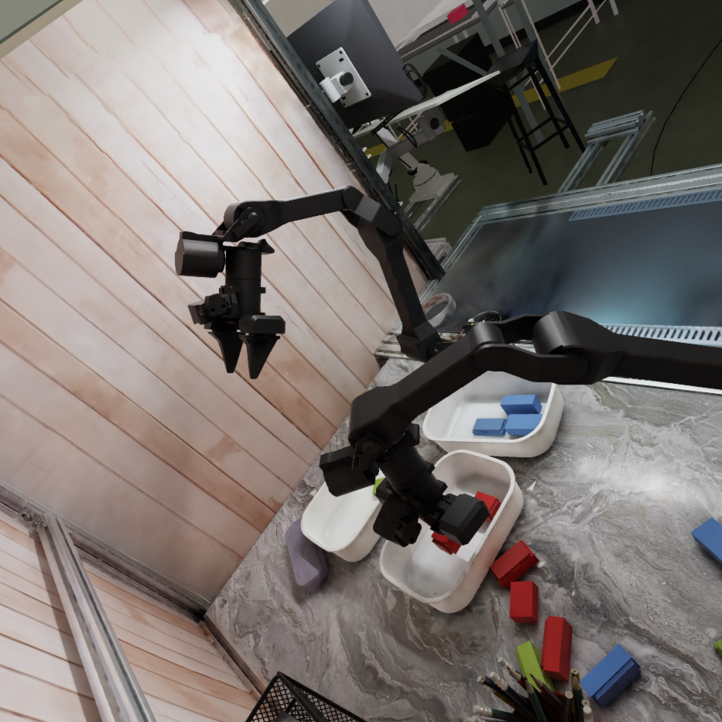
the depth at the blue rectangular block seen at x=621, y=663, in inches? Around 24 in.
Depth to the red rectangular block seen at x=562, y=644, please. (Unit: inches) Around 26 in.
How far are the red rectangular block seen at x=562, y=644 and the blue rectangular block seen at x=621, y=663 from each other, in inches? Around 3 in.
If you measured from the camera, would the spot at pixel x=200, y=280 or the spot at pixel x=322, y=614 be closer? The spot at pixel x=322, y=614.
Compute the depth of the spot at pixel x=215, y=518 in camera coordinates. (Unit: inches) Around 48 in.
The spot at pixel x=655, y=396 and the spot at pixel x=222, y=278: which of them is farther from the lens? The spot at pixel x=222, y=278.
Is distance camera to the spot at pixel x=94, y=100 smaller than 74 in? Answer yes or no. Yes.
